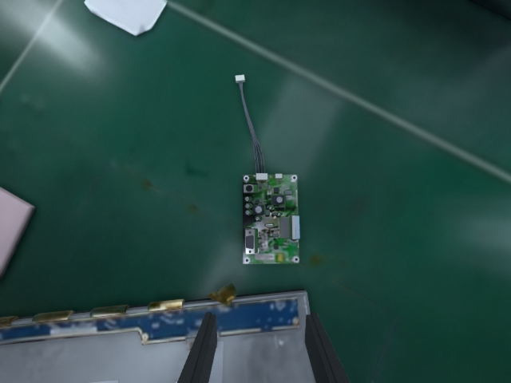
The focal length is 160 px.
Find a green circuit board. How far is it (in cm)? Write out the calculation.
Location: (264, 240)
Edges: (271, 174), (271, 264)
Apparent span = 264 − 174 = 90 px
Real span ≈ 11.5 cm
Depth = focal length × real span / apparent span = 160 × 11.5 / 90 = 20.4 cm
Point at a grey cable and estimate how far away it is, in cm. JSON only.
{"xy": [239, 79], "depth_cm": 22.2}
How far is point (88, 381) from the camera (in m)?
0.188
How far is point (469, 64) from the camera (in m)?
0.229
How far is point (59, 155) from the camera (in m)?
0.220
